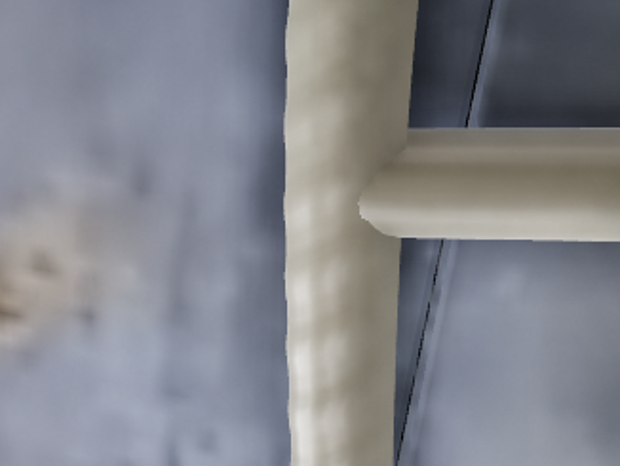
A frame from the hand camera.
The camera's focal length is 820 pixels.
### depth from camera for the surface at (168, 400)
It's about 10.1 centimeters away.

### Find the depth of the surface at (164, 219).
Depth: 9.1 centimeters.

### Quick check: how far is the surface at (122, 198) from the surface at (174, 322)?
Just about 1.6 centimeters.

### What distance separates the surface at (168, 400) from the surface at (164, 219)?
I'd say 2.4 centimeters.

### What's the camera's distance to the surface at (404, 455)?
Depth: 10.1 centimeters.

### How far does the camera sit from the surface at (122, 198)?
About 9.0 centimeters.

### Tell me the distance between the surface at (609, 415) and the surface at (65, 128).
Best guess: 6.8 centimeters.

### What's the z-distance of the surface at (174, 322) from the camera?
Approximately 9.7 centimeters.

